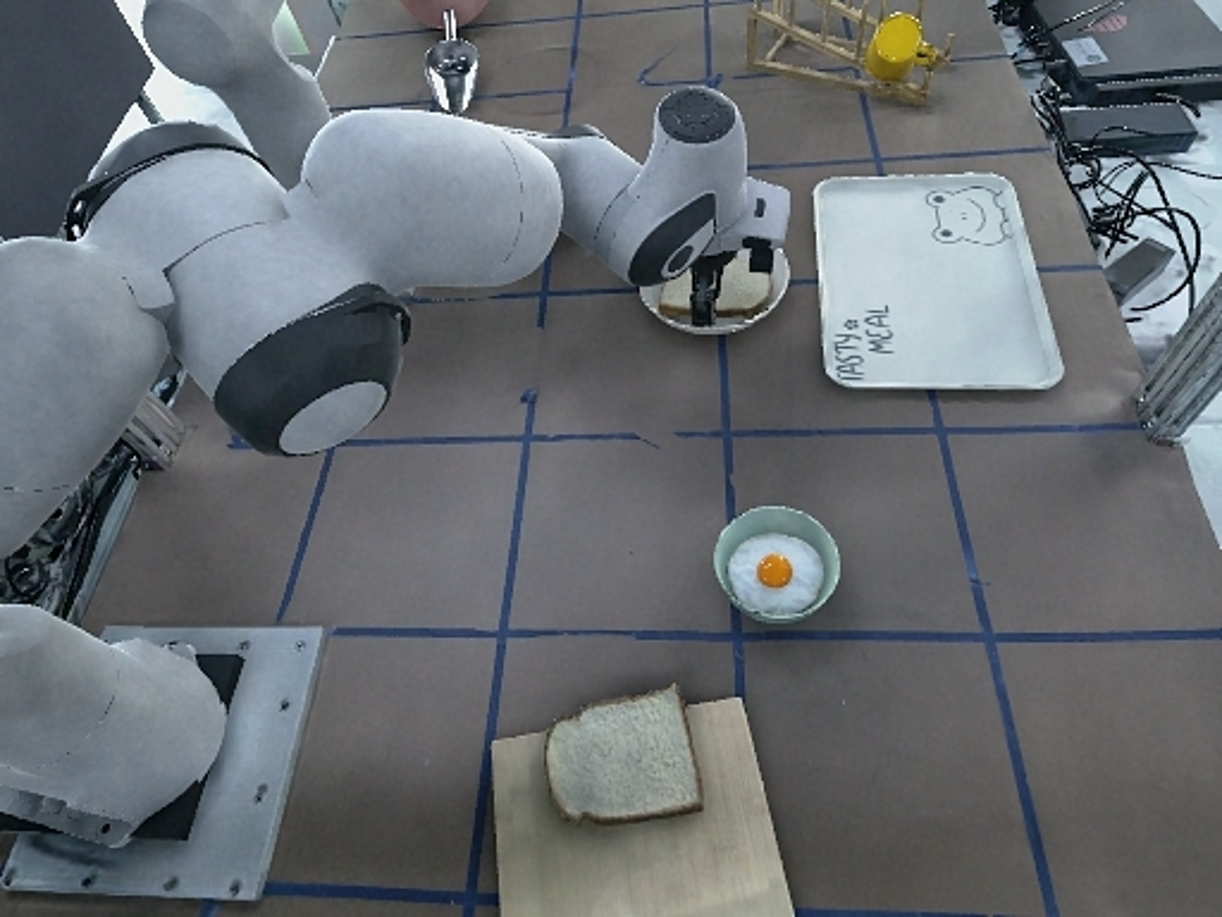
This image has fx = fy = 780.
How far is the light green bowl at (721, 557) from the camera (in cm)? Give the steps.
Actual span ≈ 11.7 cm
Edges: (734, 520), (819, 606)
Apparent span = √((819 − 734)² + (606 − 520)²) = 121 px
Distance from the camera = focal length × actual span ÷ apparent span = 780 × 11.7 ÷ 121 = 75.4 cm
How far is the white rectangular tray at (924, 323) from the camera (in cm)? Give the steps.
Actual span ≈ 26.8 cm
Edges: (818, 286), (1040, 279)
Apparent span = √((1040 − 818)² + (286 − 279)²) = 222 px
Distance from the camera = focal length × actual span ÷ apparent span = 780 × 26.8 ÷ 222 = 94.2 cm
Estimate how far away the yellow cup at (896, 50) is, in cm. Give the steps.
Actual span ≈ 8.4 cm
Edges: (880, 23), (909, 72)
Apparent span = √((909 − 880)² + (72 − 23)²) = 57 px
Distance from the camera = focal length × actual span ÷ apparent span = 780 × 8.4 ÷ 57 = 114.9 cm
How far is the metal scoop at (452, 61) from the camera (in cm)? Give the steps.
Actual span ≈ 9.1 cm
Edges: (424, 55), (476, 66)
Apparent span = √((476 − 424)² + (66 − 55)²) = 53 px
Distance from the camera = focal length × actual span ÷ apparent span = 780 × 9.1 ÷ 53 = 133.9 cm
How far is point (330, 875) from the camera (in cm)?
69.5
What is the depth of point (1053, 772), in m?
0.676
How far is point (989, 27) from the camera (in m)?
1.295
